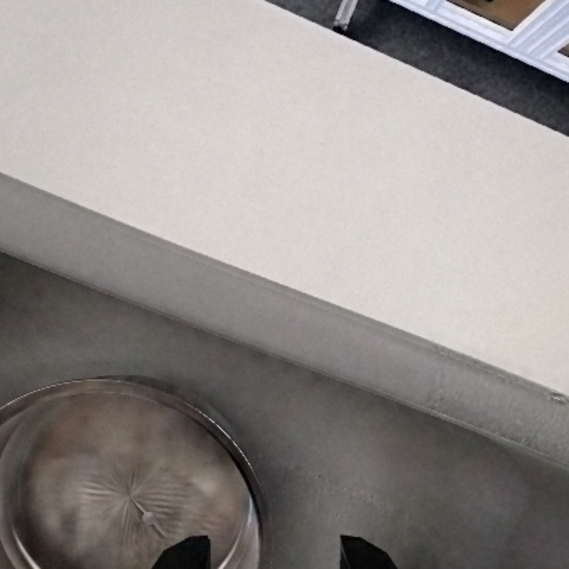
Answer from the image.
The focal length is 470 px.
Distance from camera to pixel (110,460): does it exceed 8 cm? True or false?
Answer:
true
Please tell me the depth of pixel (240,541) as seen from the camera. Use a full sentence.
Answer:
Pixel (240,541) appears at a camera distance of 15.8 cm.
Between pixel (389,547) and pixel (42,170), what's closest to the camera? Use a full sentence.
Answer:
Between pixel (389,547) and pixel (42,170), the one closer to the camera is pixel (42,170).
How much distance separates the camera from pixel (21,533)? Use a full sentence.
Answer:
The distance from the camera to pixel (21,533) comes out to 15.5 cm.
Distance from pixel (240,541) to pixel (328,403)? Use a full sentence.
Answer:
The segment joining pixel (328,403) and pixel (240,541) has a length of 5.8 cm.
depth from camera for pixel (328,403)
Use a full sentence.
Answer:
The estimated depth of pixel (328,403) from the camera is 15.9 cm.
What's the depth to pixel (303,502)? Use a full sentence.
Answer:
The depth of pixel (303,502) is 16.1 cm.
